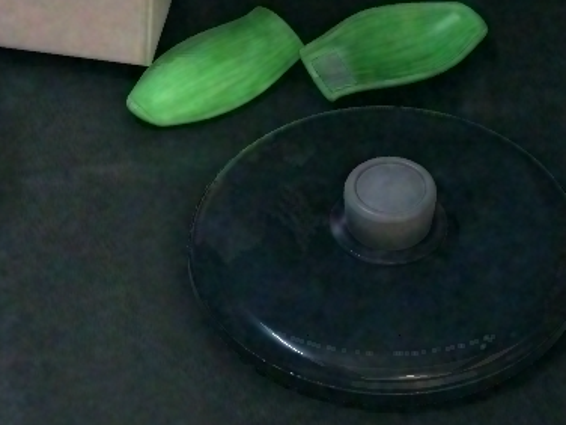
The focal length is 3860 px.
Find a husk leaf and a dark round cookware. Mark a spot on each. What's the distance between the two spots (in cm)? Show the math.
Husk leaf: at (413, 35), depth ~ 117.5 cm
Dark round cookware: at (365, 311), depth ~ 108.7 cm
Offset across the image ~ 9.0 cm
Depth offset = 117.5 - 108.7 = 8.8 cm
Straight-line distance = sqrt(offset across the image**2 + depth offset**2) = sqrt(9.0**2 + 8.8**2) = 12.6 cm
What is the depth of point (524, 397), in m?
1.083
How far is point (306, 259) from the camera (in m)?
1.101
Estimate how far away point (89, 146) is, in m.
1.156
